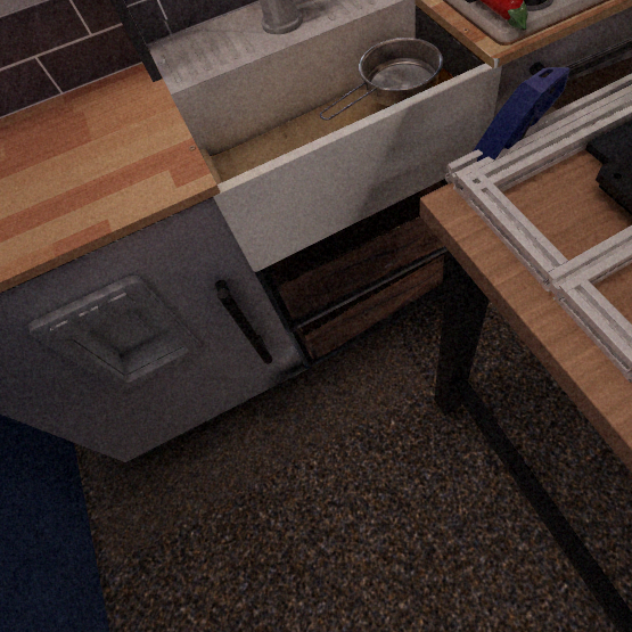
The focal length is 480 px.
Tell me the distance from the camera to the surface at (25,434). (in millimeters)
In this image, the depth of the surface at (25,434) is roughly 796 mm.
In three-dimensional space, how far apart are the surface at (631,167) and the surface at (71,478) in millimeters?
The distance of the surface at (631,167) from the surface at (71,478) is about 903 mm.
In this image, which is closer: the surface at (71,478) or the surface at (631,167)?
In the comparison between the surface at (71,478) and the surface at (631,167), the closer to the camera is the surface at (631,167).
How much depth separates the surface at (524,599) from the surface at (277,437) in millimeters?
The surface at (277,437) is more remote from the camera than the surface at (524,599) by 173 mm.
